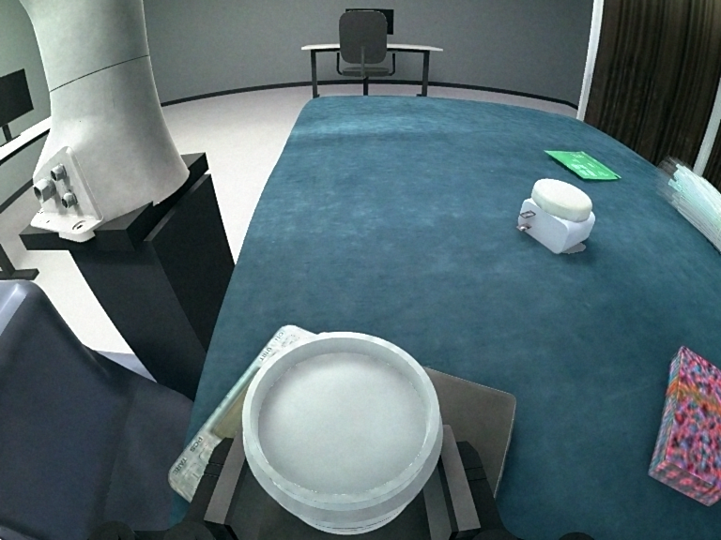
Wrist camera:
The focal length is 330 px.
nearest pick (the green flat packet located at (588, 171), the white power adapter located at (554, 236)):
the white power adapter
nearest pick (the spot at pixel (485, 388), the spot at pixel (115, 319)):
the spot at pixel (485, 388)
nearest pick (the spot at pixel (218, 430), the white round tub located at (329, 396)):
the white round tub located at (329, 396)
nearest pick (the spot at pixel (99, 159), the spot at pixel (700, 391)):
the spot at pixel (700, 391)
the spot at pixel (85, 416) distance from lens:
22.1 centimeters
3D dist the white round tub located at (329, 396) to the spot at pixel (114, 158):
29.2 centimeters
